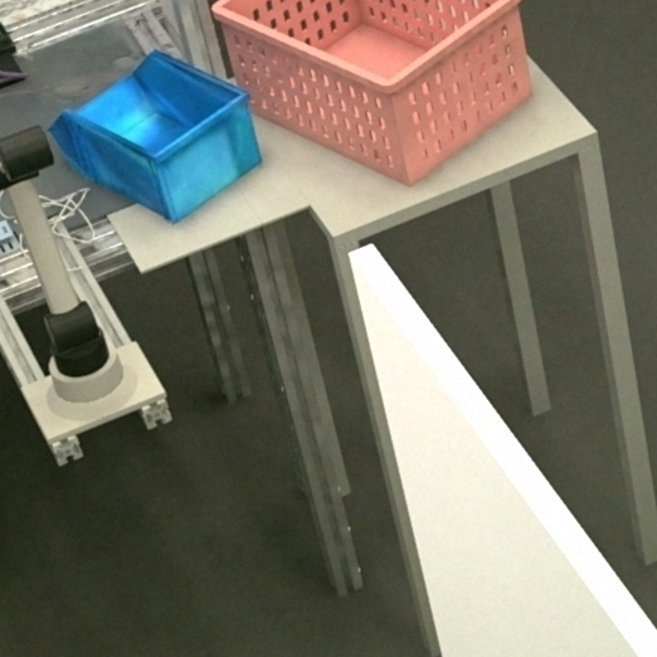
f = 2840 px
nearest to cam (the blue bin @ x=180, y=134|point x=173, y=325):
The blue bin @ x=180, y=134.
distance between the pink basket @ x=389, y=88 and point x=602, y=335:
0.55 m.
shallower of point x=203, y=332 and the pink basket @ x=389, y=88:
The pink basket @ x=389, y=88.
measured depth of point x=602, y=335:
3.83 m.
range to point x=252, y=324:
4.67 m.
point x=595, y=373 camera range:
4.41 m.
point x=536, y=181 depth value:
4.82 m.
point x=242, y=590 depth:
4.19 m.
